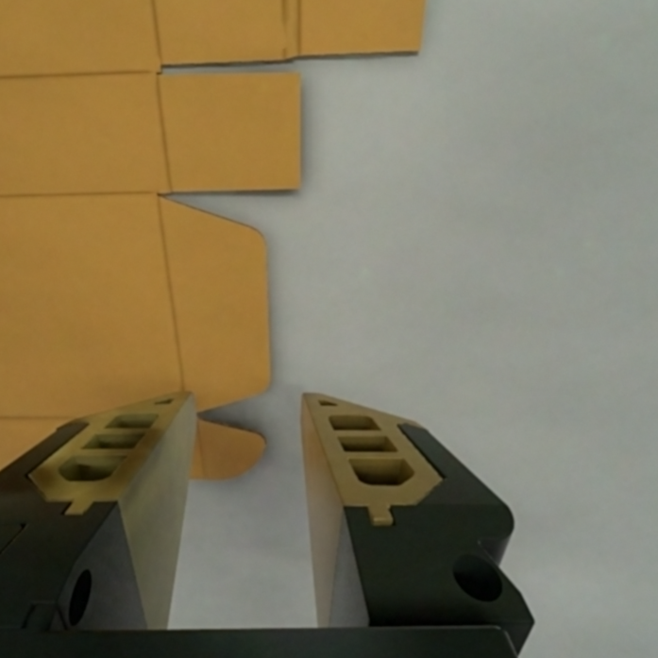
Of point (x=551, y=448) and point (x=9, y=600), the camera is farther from point (x=551, y=448).
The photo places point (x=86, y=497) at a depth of 6.3 cm.
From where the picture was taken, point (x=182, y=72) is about 12.7 cm away.
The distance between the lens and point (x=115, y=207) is 14.2 cm.
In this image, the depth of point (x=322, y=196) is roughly 15.2 cm.
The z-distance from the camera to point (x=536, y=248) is 17.1 cm.
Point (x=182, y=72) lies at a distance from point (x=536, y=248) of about 14.3 cm.
